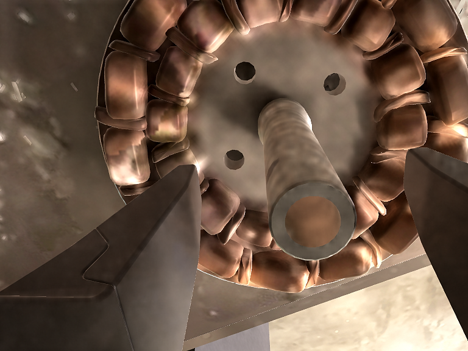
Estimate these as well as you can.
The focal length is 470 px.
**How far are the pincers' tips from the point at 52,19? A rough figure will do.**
14 centimetres.

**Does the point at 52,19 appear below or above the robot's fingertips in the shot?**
Above.

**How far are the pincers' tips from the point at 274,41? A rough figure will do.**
7 centimetres.

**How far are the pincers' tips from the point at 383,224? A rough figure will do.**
8 centimetres.

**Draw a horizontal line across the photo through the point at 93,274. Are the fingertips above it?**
Yes.

